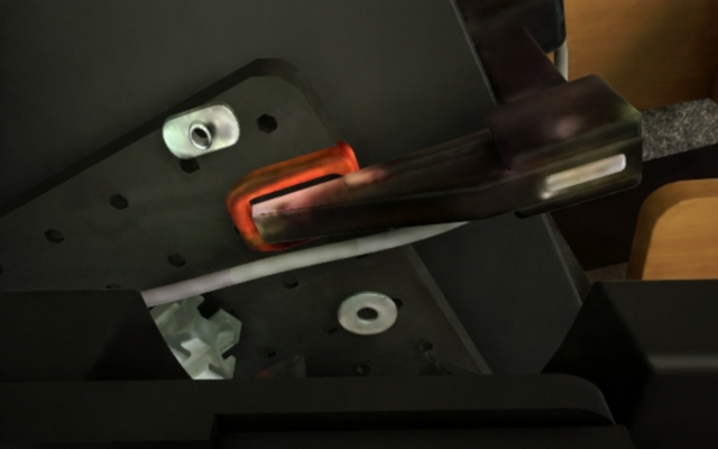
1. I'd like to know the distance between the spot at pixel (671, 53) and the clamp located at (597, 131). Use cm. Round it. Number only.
96
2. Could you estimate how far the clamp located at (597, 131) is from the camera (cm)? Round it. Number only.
11
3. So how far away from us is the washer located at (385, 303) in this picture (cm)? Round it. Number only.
18
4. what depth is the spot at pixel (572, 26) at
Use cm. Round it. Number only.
88
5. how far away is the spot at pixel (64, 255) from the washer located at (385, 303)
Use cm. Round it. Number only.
10
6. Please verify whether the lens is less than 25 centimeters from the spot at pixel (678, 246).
No.
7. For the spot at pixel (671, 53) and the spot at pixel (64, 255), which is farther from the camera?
spot at pixel (671, 53)
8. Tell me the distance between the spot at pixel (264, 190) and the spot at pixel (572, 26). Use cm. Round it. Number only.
88
